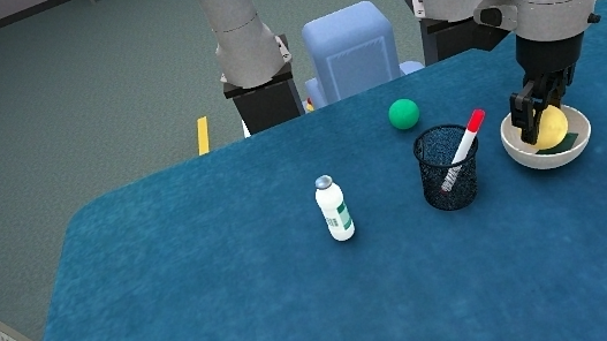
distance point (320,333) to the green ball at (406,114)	404 millimetres
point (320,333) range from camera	588 millimetres
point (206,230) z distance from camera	792 millimetres
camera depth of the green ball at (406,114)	785 millimetres
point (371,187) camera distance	746 millimetres
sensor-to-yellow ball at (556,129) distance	607 millimetres
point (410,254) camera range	631 millimetres
